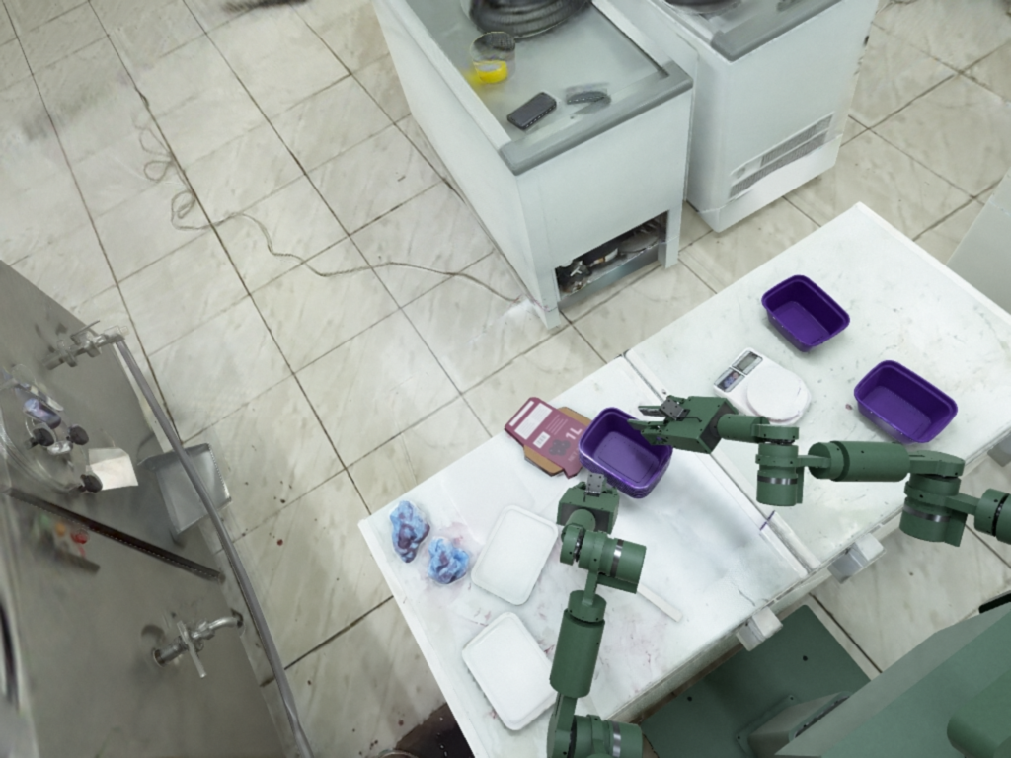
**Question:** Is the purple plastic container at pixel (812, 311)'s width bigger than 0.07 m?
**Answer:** Yes.

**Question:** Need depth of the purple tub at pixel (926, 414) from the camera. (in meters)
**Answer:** About 1.38 m.

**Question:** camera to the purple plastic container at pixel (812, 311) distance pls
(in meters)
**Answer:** About 1.53 m.

